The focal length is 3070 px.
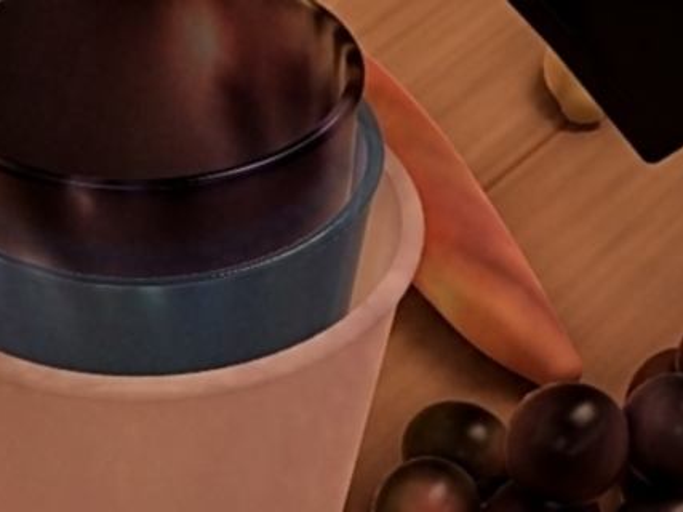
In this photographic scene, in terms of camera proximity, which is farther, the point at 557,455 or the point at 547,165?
the point at 547,165

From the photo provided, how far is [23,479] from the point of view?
51.5 centimetres

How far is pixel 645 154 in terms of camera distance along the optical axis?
49.5cm

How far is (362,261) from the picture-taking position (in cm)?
54.9

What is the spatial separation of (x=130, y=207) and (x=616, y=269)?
0.19 m

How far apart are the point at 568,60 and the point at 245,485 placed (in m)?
0.09

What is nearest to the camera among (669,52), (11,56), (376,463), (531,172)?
(669,52)

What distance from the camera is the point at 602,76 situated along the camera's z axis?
19.14 inches

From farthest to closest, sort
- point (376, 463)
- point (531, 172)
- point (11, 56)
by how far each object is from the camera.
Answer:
point (531, 172)
point (376, 463)
point (11, 56)

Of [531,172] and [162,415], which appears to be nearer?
[162,415]

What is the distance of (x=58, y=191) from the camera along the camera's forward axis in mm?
481

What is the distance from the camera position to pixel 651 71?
48.7 centimetres

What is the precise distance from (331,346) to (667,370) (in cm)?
10.9

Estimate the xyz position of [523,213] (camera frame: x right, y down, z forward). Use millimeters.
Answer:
(39, -9, 665)

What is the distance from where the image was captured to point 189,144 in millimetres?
552

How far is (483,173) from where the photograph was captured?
67.7 centimetres

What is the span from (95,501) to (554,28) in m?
0.11

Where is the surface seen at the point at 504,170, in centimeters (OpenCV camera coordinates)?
(3.6, -1.9, 67.8)

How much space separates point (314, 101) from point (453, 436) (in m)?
0.08

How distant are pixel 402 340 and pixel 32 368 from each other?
0.15 meters

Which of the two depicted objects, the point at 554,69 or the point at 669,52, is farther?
the point at 554,69

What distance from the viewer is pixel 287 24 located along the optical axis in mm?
531

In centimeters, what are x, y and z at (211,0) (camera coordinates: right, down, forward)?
(-2.3, -4.5, 53.7)
